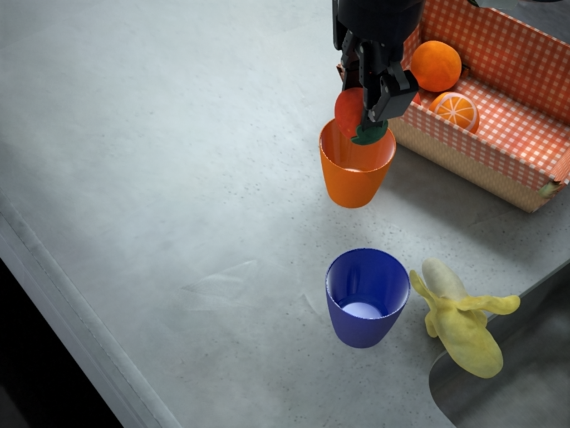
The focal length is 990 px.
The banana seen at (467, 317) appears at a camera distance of 918 millimetres.
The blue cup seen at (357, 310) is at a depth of 958 millimetres.
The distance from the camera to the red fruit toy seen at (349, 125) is 937 millimetres.
